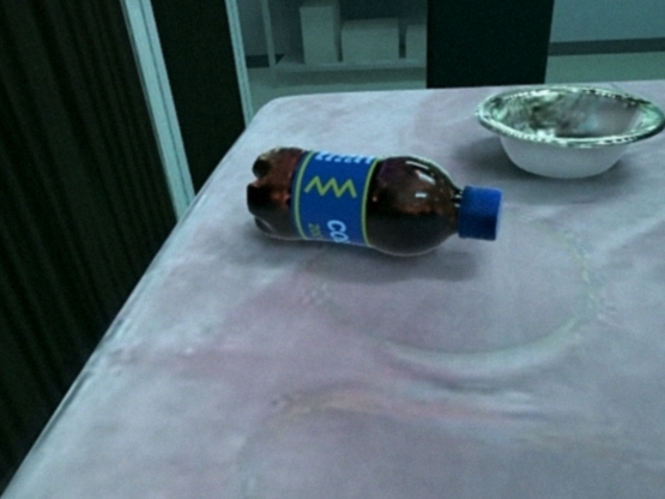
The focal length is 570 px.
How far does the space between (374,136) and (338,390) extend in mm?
308

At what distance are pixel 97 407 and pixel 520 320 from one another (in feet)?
0.665

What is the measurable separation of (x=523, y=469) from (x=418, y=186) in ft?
0.491

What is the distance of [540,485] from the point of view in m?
0.205

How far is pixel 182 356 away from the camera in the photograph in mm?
279

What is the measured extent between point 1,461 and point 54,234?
0.272 metres

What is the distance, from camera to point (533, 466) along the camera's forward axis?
21.2cm

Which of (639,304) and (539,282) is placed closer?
(639,304)

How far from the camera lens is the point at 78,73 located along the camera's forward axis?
0.745 metres

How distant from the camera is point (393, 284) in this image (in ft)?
1.037

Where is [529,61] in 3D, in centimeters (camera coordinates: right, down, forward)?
(48.8, -46.6, 140.3)

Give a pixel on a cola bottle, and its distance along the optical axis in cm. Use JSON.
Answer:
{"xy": [409, 199], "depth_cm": 30.3}

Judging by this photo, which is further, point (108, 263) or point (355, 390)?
point (108, 263)

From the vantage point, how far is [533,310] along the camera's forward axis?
0.288m

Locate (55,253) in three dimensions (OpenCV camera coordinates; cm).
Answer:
(-35.1, 0.5, 72.6)

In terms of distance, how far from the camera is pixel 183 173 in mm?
984

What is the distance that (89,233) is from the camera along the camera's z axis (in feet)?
2.583

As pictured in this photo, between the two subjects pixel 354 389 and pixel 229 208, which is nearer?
pixel 354 389

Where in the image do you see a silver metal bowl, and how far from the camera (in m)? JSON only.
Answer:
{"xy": [539, 127], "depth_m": 0.467}
